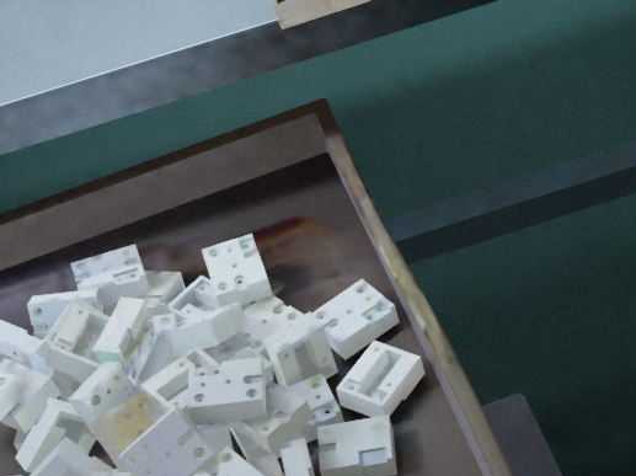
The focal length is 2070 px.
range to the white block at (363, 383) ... 99.6 centimeters
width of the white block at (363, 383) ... 3.0 centimeters
